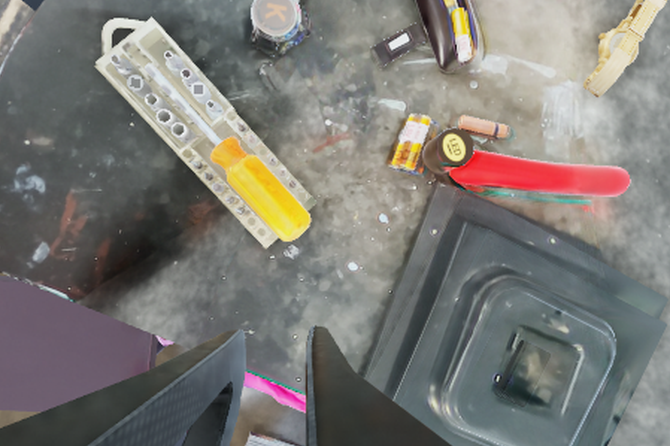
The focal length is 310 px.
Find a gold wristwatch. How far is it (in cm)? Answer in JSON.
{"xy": [627, 48], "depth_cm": 28.7}
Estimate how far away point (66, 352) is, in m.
0.514
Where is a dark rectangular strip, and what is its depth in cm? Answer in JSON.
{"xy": [406, 44], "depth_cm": 28.8}
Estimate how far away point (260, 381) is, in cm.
41.8
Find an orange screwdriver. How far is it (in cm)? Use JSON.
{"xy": [276, 208], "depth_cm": 22.9}
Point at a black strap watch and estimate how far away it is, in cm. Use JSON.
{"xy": [281, 23], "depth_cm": 26.6}
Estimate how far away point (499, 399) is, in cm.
26.2
